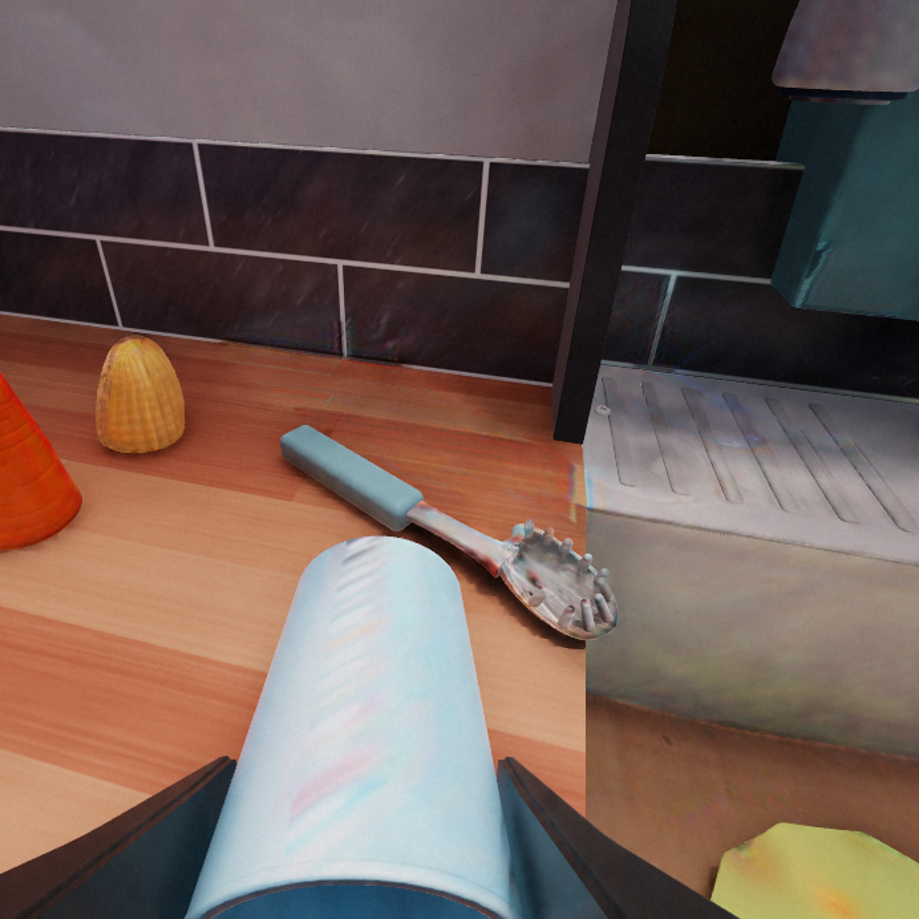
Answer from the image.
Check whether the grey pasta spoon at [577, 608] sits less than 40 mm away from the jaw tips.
No.
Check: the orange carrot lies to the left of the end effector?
Yes.
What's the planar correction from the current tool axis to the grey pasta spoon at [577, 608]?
54 mm to the right; 11 mm down.
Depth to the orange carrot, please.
156 mm.
